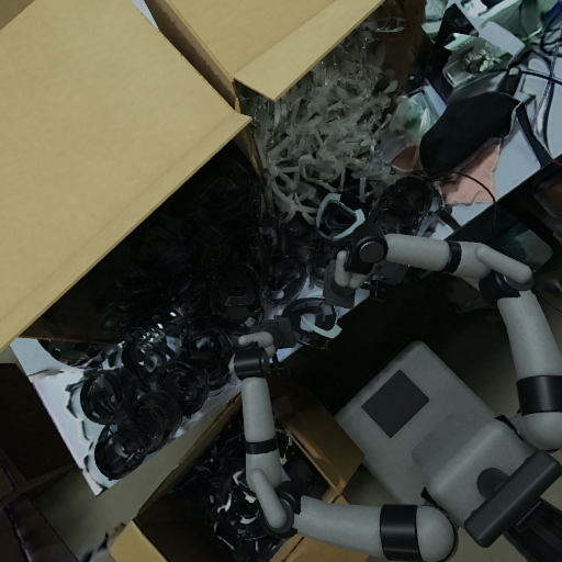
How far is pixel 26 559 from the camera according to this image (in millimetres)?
1658

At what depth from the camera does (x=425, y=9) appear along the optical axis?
3.521 feet

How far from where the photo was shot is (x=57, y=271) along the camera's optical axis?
2.571ft

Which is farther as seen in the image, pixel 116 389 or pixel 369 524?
pixel 116 389

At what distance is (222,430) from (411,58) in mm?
1408

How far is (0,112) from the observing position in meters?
0.86

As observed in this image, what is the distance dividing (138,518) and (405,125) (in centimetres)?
147.4

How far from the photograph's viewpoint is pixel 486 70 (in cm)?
118.1

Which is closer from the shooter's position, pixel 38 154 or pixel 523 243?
pixel 38 154

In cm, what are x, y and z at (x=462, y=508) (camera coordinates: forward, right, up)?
(83.1, 33.1, -41.5)

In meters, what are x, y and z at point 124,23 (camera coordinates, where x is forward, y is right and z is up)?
(0.861, -0.295, 0.485)

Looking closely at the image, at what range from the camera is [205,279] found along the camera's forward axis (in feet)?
3.69

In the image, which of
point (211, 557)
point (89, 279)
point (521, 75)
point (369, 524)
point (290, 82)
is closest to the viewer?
point (290, 82)

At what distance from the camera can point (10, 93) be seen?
86.2 cm

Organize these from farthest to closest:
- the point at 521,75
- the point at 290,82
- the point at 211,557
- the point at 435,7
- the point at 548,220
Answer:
the point at 211,557, the point at 548,220, the point at 521,75, the point at 435,7, the point at 290,82

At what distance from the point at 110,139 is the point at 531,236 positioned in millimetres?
1309

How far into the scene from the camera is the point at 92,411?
3.895 ft

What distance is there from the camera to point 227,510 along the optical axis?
1620 millimetres

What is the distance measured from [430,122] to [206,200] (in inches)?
27.03

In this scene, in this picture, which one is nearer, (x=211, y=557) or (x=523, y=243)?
(x=523, y=243)

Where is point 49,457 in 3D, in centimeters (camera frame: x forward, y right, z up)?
(173.4, -87.8, -67.0)

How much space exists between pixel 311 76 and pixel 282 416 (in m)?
1.02

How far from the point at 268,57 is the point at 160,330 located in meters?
0.69
